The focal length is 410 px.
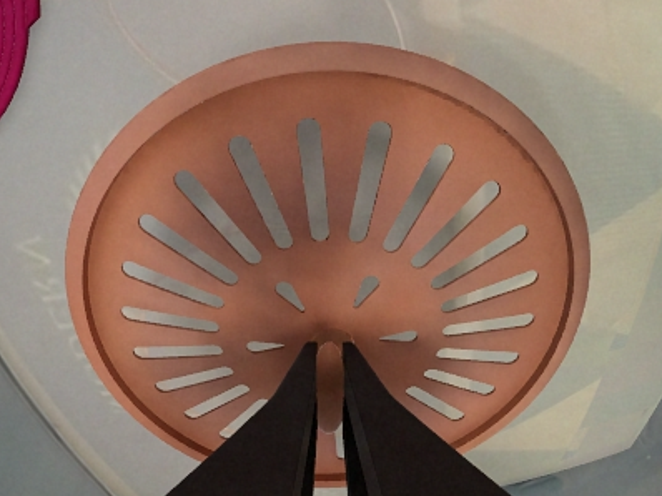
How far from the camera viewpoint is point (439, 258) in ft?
0.348

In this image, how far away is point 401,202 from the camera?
9.8cm

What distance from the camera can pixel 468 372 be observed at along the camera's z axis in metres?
0.127

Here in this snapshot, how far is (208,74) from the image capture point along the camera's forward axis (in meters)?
0.078

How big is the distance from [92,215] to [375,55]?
0.256ft

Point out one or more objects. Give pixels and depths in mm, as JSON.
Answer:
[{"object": "pink slotted lid", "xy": [360, 99], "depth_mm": 86}]

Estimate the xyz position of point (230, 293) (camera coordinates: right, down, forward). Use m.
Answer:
(-0.028, 0.013, 0.109)

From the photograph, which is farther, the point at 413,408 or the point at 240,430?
the point at 413,408

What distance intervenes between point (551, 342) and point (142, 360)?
0.139 meters

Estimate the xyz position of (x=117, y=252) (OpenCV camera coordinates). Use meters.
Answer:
(-0.059, 0.001, 0.101)

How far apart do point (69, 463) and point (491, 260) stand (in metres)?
0.387

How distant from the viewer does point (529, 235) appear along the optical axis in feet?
0.340

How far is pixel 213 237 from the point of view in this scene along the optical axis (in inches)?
3.96

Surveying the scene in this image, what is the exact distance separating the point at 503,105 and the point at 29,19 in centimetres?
20.1

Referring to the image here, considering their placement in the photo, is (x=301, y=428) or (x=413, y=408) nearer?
(x=301, y=428)

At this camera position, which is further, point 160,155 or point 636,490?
point 636,490

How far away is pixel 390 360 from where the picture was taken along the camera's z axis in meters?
0.123

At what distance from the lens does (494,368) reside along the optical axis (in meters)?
0.127
